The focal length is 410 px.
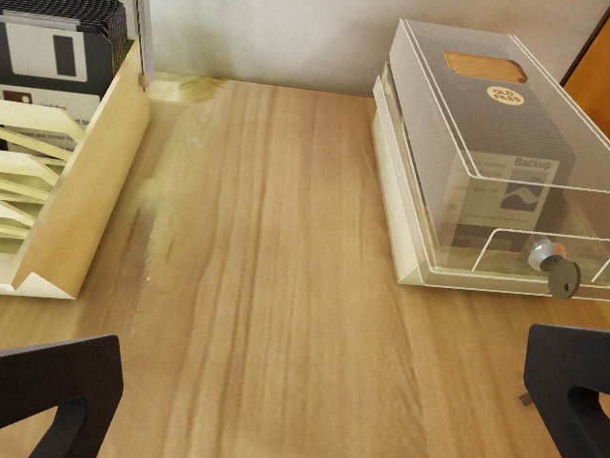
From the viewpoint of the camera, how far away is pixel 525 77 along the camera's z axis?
12.00 inches

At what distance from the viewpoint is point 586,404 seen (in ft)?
0.245

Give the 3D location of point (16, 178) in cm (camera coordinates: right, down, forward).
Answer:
(-21.7, -3.8, 30.8)

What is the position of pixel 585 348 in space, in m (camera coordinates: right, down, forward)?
(0.048, 0.021, 0.070)

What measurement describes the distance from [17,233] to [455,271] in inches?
10.45

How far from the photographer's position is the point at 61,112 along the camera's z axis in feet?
0.781

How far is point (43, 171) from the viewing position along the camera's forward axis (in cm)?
22.8

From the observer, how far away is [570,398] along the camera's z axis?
7.5 cm

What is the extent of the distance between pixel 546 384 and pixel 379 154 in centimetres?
31.5

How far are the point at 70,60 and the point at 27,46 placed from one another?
2.9 centimetres

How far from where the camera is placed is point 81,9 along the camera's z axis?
304 mm

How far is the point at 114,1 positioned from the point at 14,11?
0.068 m

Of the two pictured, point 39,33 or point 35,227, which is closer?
point 35,227

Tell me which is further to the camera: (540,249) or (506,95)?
(506,95)

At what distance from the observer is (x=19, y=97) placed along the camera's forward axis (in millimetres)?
301

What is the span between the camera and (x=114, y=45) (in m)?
0.312

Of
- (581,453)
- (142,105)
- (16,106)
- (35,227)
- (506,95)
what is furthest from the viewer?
(142,105)
